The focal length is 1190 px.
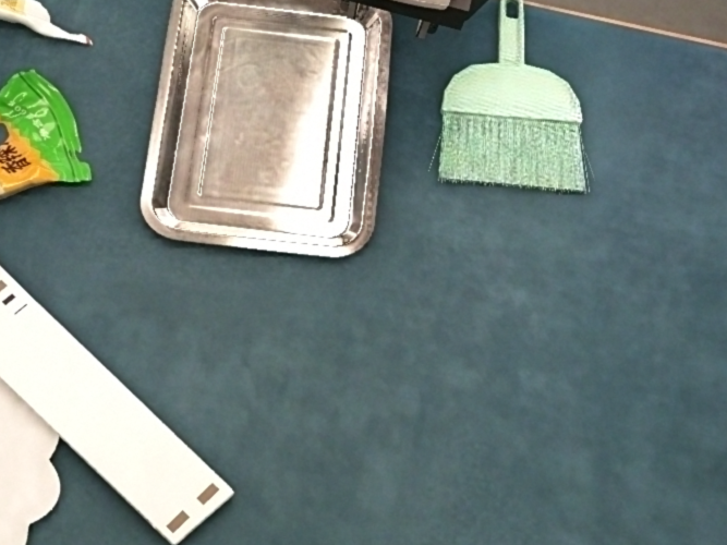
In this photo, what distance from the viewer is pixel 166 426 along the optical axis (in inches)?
33.22

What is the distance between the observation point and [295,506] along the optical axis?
84.7 centimetres

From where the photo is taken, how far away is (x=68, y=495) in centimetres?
83.2

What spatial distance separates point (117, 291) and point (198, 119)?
16.0 centimetres

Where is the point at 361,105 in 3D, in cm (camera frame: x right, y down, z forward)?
(-0.2, -13.7, 97.5)

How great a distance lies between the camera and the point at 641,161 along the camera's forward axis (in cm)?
98.4

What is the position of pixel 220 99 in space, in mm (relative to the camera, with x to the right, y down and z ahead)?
(-117, -141, 964)

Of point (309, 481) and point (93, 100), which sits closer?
point (309, 481)

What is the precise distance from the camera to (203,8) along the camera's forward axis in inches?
39.22

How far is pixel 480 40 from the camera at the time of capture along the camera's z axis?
3.329ft

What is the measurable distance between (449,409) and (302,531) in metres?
0.142

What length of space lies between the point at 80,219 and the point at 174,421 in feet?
0.588

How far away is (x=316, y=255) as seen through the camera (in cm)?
91.2

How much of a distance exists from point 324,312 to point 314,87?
19.7 cm

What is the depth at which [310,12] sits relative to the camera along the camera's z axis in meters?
1.004

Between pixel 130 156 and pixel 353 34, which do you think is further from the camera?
pixel 353 34

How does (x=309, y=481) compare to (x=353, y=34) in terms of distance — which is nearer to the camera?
(x=309, y=481)

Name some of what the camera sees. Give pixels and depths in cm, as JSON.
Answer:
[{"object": "light green hand brush", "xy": [484, 114], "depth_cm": 97.9}, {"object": "silver metal tray", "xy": [254, 77], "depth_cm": 97.5}, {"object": "long white slab", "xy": [101, 403], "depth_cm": 84.4}]
